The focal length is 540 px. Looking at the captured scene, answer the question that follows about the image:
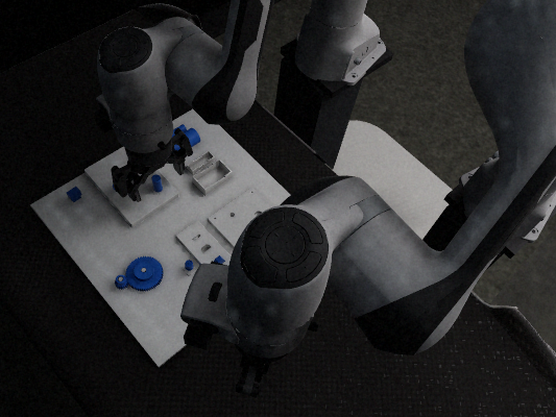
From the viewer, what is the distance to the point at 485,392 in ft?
2.928

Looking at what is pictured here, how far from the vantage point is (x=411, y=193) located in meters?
1.685

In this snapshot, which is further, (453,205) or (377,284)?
(453,205)

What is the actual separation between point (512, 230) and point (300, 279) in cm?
18.2

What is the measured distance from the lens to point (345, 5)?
1.029 metres

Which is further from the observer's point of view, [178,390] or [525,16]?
[178,390]

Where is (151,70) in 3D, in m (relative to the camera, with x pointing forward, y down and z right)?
(0.699, -0.179, -0.163)

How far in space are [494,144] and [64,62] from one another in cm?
171.7

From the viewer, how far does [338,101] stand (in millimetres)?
1265

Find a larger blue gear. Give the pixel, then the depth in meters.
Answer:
(131, 272), 0.920 meters

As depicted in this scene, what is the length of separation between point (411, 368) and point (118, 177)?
57.9cm

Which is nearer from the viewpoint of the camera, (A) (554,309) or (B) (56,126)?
(B) (56,126)

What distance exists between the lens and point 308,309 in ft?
1.474

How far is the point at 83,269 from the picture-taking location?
36.42 inches

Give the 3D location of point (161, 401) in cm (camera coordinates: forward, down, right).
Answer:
(83.7, 30.0, -18.1)

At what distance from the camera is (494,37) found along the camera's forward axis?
1.386 ft

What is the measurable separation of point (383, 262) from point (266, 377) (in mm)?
482

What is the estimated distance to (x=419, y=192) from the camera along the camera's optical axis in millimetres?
1690
